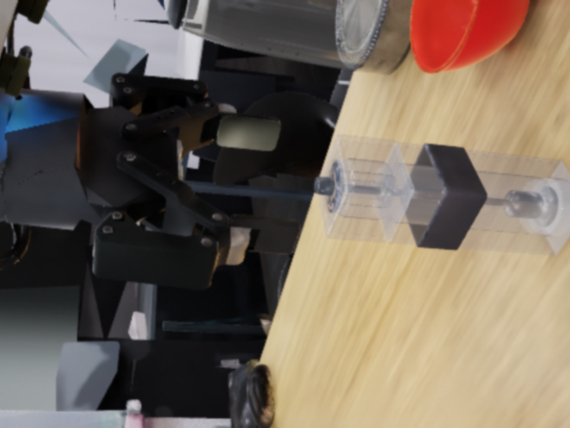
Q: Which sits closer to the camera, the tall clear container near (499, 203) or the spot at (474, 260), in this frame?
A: tall clear container near (499, 203)
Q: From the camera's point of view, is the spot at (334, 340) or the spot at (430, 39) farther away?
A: spot at (334, 340)
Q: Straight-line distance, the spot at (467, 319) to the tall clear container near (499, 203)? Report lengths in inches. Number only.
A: 6.6
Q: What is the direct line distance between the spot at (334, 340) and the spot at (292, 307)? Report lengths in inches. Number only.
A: 7.9
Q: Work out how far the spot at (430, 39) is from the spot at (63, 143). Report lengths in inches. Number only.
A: 13.0
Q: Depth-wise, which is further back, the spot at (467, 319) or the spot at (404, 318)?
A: spot at (404, 318)
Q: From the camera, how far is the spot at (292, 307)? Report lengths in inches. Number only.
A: 40.7
